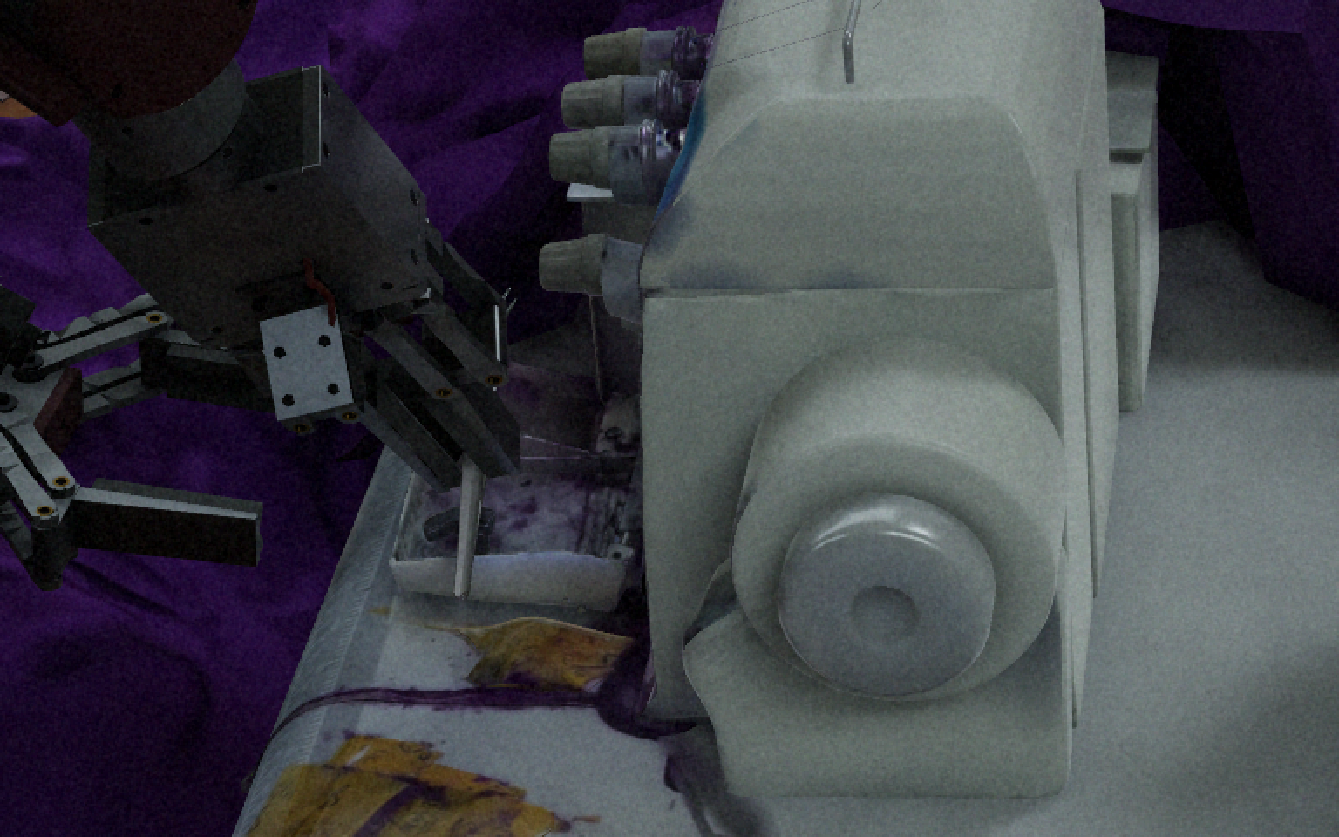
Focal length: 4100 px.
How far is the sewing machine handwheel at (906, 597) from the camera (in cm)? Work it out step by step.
Physical span ≈ 6.6 cm
Endpoints: (779, 579), (993, 610)
Apparent span = √((993 - 779)² + (610 - 579)²) = 216 px
Distance from the camera = focal length × physical span / apparent span = 4100 × 6.6 / 216 = 125.3 cm
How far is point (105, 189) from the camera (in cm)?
129.0
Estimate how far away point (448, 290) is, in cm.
158.3
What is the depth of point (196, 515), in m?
1.439
